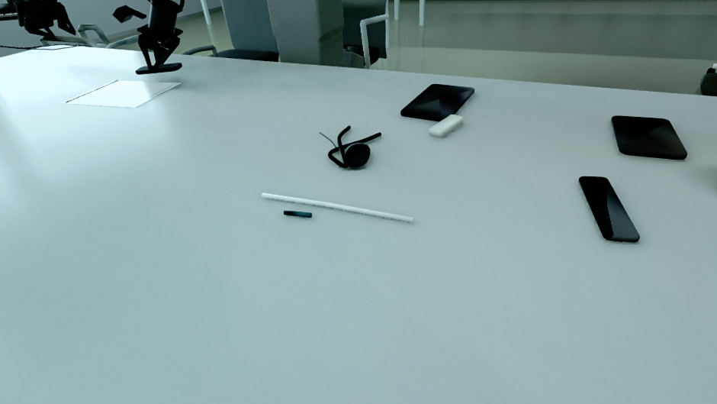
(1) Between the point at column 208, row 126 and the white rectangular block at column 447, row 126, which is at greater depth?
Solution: the point at column 208, row 126
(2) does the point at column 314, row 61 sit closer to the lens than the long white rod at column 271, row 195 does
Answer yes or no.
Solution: no
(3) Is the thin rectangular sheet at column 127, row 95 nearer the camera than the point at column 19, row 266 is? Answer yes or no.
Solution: no
